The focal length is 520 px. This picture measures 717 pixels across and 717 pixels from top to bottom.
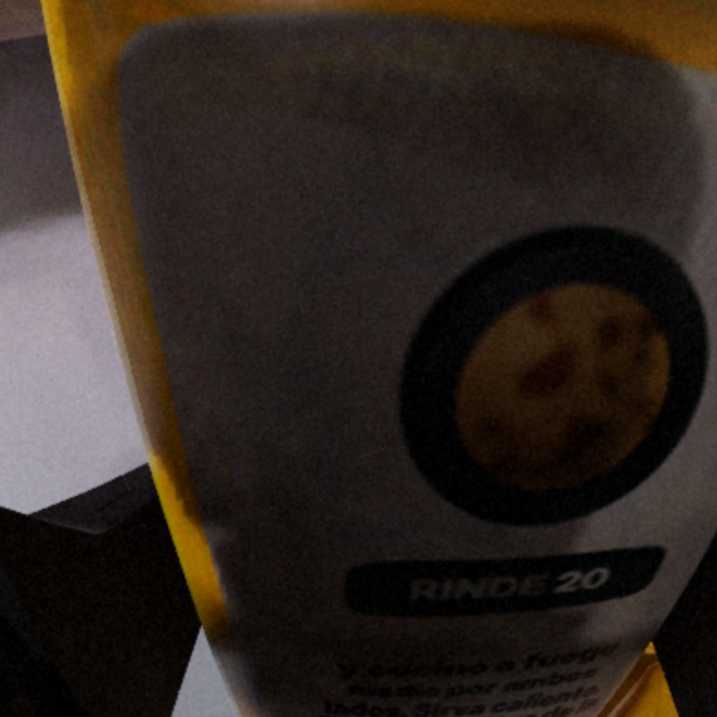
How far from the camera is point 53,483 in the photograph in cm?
33.3

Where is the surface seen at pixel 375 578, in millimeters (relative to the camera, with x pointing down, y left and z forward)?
(22, -2, 48)

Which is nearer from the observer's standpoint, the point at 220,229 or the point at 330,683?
the point at 220,229

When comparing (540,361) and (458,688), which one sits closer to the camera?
(540,361)

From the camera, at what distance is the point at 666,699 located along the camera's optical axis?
12.8 cm

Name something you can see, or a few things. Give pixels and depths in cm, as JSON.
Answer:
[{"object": "food pack", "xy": [505, 75], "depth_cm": 2.8}]

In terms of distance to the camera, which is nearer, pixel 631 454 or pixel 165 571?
pixel 631 454

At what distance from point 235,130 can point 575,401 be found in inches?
1.27

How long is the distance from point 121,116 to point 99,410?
13.95 inches

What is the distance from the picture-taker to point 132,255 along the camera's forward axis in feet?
0.12

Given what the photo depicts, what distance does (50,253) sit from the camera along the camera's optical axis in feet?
0.93

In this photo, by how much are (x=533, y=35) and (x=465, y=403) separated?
0.03 m

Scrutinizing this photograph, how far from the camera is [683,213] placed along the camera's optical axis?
3.2cm

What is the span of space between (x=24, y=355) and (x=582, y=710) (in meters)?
0.35

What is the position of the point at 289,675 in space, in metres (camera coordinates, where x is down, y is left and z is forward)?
(0.041, 0.009, 0.058)

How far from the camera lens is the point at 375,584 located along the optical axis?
4.9 cm

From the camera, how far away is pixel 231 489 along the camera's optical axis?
44 millimetres

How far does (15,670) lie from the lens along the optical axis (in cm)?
4.1
